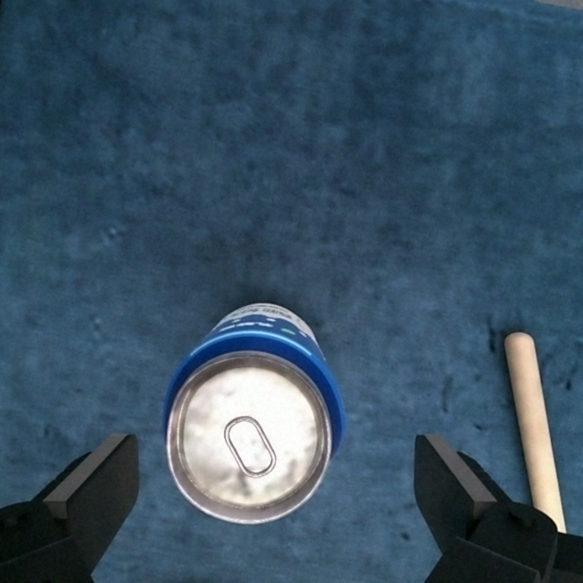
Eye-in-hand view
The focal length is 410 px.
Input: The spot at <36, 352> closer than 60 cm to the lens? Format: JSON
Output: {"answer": true}
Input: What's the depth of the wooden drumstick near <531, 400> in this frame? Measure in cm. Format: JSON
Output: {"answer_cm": 23.4}
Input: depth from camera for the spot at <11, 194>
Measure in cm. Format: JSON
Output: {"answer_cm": 23.4}
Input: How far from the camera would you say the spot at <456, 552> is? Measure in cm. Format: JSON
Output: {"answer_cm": 6.5}
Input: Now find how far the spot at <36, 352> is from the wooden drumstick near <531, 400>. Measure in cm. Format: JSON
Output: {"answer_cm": 28.9}
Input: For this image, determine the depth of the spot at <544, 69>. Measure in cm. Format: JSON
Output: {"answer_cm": 23.2}
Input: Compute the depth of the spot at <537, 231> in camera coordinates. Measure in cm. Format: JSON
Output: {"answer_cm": 24.0}
